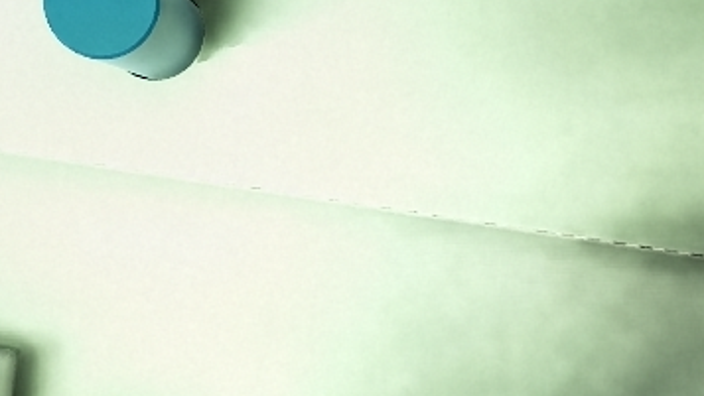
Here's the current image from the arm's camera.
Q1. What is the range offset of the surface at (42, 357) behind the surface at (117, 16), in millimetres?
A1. Approx. 52 mm

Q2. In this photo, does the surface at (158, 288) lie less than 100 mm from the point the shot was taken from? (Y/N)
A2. N

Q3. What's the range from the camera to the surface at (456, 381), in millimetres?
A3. Approx. 185 mm

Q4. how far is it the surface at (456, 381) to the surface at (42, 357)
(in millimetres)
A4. Approx. 79 mm

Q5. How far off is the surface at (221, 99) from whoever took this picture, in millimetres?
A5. Approx. 168 mm

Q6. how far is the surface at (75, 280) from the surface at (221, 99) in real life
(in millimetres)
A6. Approx. 47 mm

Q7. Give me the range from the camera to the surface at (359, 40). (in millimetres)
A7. Approx. 168 mm

